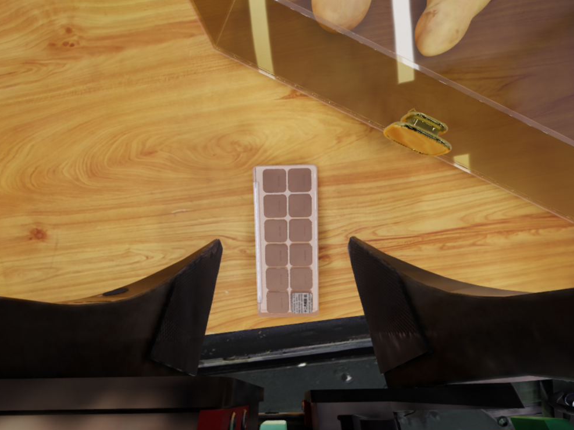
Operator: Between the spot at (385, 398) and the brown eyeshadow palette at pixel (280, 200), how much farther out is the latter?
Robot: 11.6 cm
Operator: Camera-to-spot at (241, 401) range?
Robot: 3.5 cm
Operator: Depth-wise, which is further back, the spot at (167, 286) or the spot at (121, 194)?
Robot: the spot at (121, 194)
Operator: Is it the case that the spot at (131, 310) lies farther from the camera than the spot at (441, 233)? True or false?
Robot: false
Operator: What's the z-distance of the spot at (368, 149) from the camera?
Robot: 18.8 cm
